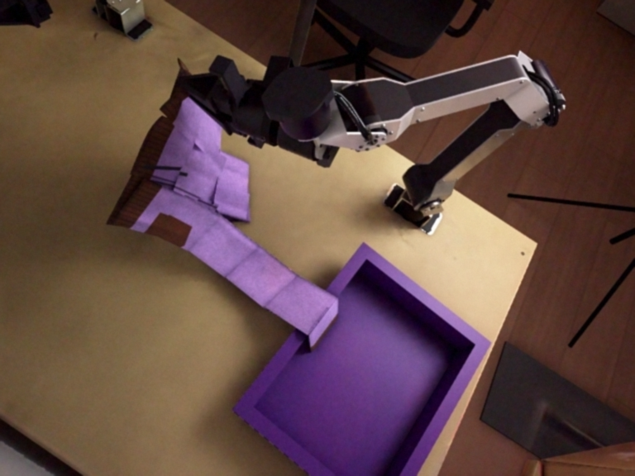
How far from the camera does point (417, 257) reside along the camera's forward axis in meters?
0.932

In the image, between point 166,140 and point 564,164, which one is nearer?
point 166,140

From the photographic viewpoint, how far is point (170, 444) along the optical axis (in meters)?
0.733

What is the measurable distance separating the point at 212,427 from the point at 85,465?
182 mm

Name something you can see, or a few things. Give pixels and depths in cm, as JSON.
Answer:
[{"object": "purple cloth", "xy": [182, 179], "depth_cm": 69.9}, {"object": "tub", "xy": [392, 335], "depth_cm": 86.1}]

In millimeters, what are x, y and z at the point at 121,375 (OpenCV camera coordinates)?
(-302, 212, 752)

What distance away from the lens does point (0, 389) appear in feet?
2.339

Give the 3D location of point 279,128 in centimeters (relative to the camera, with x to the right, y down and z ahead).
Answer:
(-4.4, -12.5, 55.8)

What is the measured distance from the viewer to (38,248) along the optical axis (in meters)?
0.795

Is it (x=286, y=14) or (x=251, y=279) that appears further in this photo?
(x=286, y=14)

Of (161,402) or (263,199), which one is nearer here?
(161,402)

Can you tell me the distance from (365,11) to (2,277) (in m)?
1.267

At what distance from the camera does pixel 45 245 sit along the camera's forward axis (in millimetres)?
799

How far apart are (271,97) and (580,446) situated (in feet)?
5.663

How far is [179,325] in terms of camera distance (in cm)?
79.7

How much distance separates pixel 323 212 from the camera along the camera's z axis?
3.034ft

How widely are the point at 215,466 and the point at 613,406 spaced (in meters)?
1.609

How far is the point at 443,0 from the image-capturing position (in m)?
1.632
